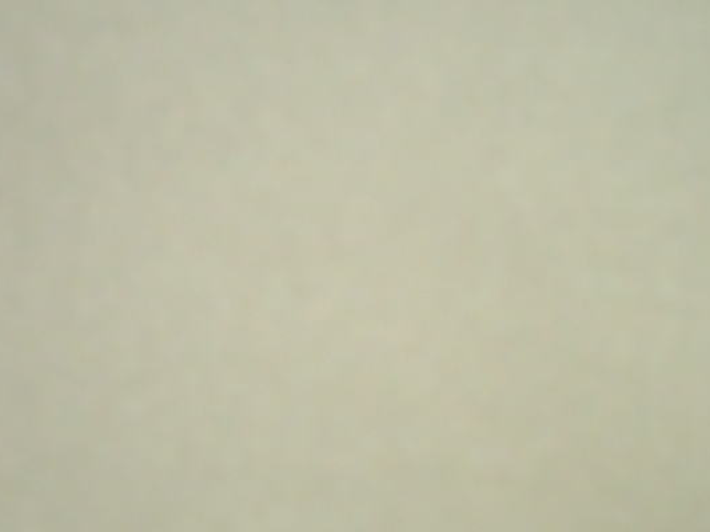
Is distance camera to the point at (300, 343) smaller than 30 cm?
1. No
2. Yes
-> 2
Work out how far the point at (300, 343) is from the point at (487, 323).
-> 1.2 cm
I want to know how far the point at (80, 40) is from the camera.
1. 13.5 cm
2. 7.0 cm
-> 1
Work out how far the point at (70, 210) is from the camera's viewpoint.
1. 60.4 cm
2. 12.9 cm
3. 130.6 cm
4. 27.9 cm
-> 2
